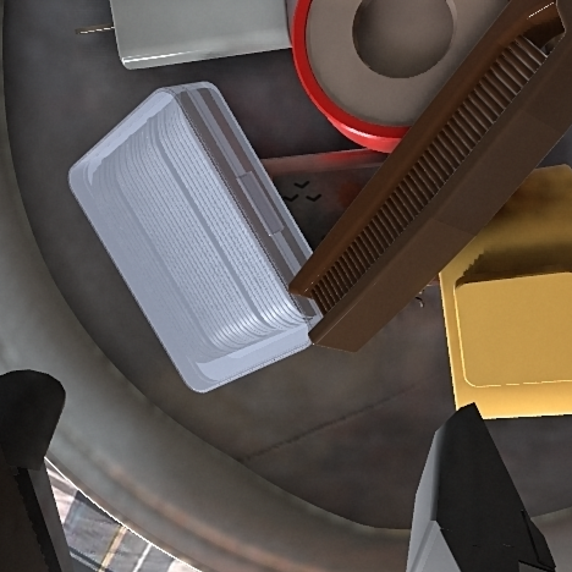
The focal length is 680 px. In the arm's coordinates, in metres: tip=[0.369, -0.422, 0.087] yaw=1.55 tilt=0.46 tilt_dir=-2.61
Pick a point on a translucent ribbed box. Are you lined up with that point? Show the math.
Translucent ribbed box: pixel (225, 292)
Spot straight below the gripper: (310, 294)
Error right in the image ≈ -0.025 m
Error up in the image ≈ -0.005 m
Image right, in the arm's axes = (cos(yaw), sin(yaw)) = (cos(1.55), sin(1.55)) = (0.021, 1.000)
Image up, in the arm's axes = (-sin(yaw), cos(yaw)) = (-1.000, 0.021)
Move = error right * image right + error up * image up = -0.025 * (0.021, 1.000) + (-0.005) * (-1.000, 0.021) = (0.004, -0.025) m
New position = tip + move = (0.369, -0.422) + (0.004, -0.025) = (0.373, -0.447) m
Length of the move = sqrt(0.004^2 + (-0.025)^2) = 0.025 m
Lined up (within 0.02 m)? 0.025 >= 0.02, so no
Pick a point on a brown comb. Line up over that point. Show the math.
Brown comb: pixel (440, 210)
Spot straight below the gripper: (310, 294)
Error right in the image ≈ 0.027 m
Error up in the image ≈ 0.028 m
Image right, in the arm's axes = (cos(yaw), sin(yaw)) = (cos(1.55), sin(1.55)) = (0.021, 1.000)
Image up, in the arm's axes = (-sin(yaw), cos(yaw)) = (-1.000, 0.021)
Move = error right * image right + error up * image up = 0.027 * (0.021, 1.000) + 0.028 * (-1.000, 0.021) = (-0.027, 0.028) m
New position = tip + move = (0.369, -0.422) + (-0.027, 0.028) = (0.342, -0.394) m
Length of the move = sqrt((-0.027)^2 + 0.028^2) = 0.039 m
Lined up already (within 0.02 m)? 0.039 >= 0.02, so no
